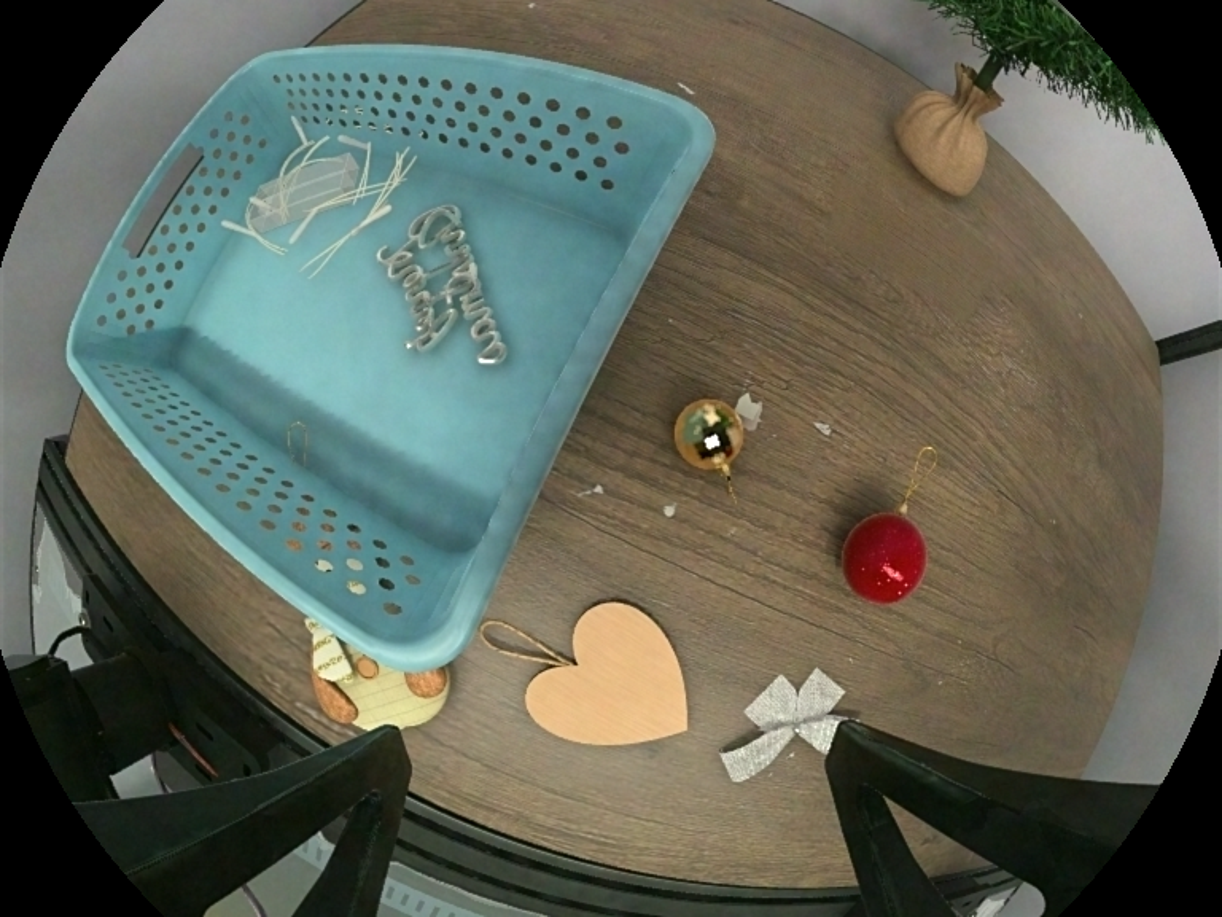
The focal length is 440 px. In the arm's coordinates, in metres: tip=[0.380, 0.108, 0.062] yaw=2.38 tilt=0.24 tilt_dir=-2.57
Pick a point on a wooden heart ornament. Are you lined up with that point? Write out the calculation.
Wooden heart ornament: pixel (614, 674)
Where the gripper would land: (600, 618)
Gap right in the image ≈ 0.006 m
Gap up in the image ≈ -0.027 m
Image right, in the arm's axes = (cos(yaw), sin(yaw)) = (cos(2.38), sin(2.38)) = (-0.724, 0.690)
Image up, in the arm's axes = (-sin(yaw), cos(yaw)) = (-0.690, -0.724)
Move = gap right * image right + gap up * image up = 0.006 * (-0.724, 0.690) + (-0.027) * (-0.690, -0.724) = (0.014, 0.024) m
Target = tip + move = (0.380, 0.108) + (0.014, 0.024) = (0.394, 0.132) m
Distance to move = sqrt(0.014^2 + 0.024^2) = 0.028 m
Lined up (within 0.02 m)? 0.028 >= 0.02, so no
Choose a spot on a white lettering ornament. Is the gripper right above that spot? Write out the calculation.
White lettering ornament: pixel (424, 323)
Where the gripper would land: (600, 618)
Gap right in the image ≈ -0.086 m
Gap up in the image ≈ 0.136 m
Image right, in the arm's axes = (cos(yaw), sin(yaw)) = (cos(2.38), sin(2.38)) = (-0.724, 0.690)
Image up, in the arm's axes = (-sin(yaw), cos(yaw)) = (-0.690, -0.724)
Move = gap right * image right + gap up * image up = -0.086 * (-0.724, 0.690) + 0.136 * (-0.690, -0.724) = (-0.032, -0.158) m
Target = tip + move = (0.380, 0.108) + (-0.032, -0.158) = (0.348, -0.050) m
Distance to move = sqrt((-0.032)^2 + (-0.158)^2) = 0.161 m
Lined up (within 0.02 m)? 0.161 >= 0.02, so no
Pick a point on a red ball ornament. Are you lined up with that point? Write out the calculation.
Red ball ornament: pixel (890, 538)
Where the gripper would land: (600, 618)
Gap right in the image ≈ 0.125 m
Gap up in the image ≈ 0.035 m
Image right, in the arm's axes = (cos(yaw), sin(yaw)) = (cos(2.38), sin(2.38)) = (-0.724, 0.690)
Image up, in the arm's axes = (-sin(yaw), cos(yaw)) = (-0.690, -0.724)
Move = gap right * image right + gap up * image up = 0.125 * (-0.724, 0.690) + 0.035 * (-0.690, -0.724) = (-0.115, 0.061) m
Target = tip + move = (0.380, 0.108) + (-0.115, 0.061) = (0.265, 0.169) m
Distance to move = sqrt((-0.115)^2 + 0.061^2) = 0.130 m
Lined up (within 0.02 m)? 0.130 >= 0.02, so no
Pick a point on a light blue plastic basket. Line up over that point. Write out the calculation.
Light blue plastic basket: pixel (414, 429)
Where the gripper would land: (600, 618)
Gap right in the image ≈ -0.087 m
Gap up in the image ≈ 0.086 m
Image right, in the arm's axes = (cos(yaw), sin(yaw)) = (cos(2.38), sin(2.38)) = (-0.724, 0.690)
Image up, in the arm's axes = (-sin(yaw), cos(yaw)) = (-0.690, -0.724)
Move = gap right * image right + gap up * image up = -0.087 * (-0.724, 0.690) + 0.086 * (-0.690, -0.724) = (0.004, -0.122) m
Target = tip + move = (0.380, 0.108) + (0.004, -0.122) = (0.384, -0.014) m
Distance to move = sqrt(0.004^2 + (-0.122)^2) = 0.122 m
Lined up already (within 0.02 m)? 0.122 >= 0.02, so no
